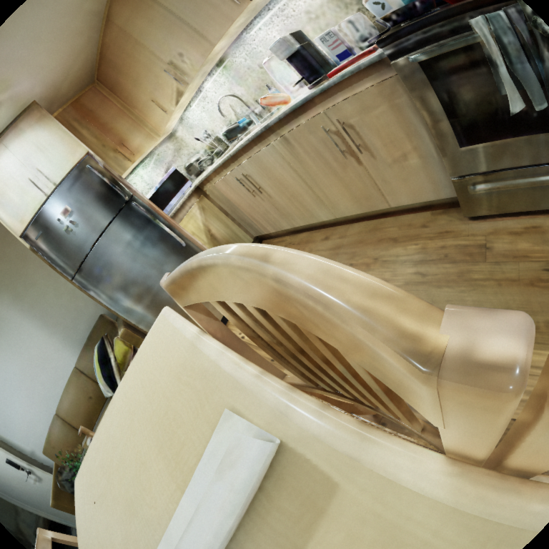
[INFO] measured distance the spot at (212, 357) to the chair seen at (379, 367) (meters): 0.295
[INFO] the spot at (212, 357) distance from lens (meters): 0.348
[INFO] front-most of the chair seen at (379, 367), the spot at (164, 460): chair seen at (379, 367)
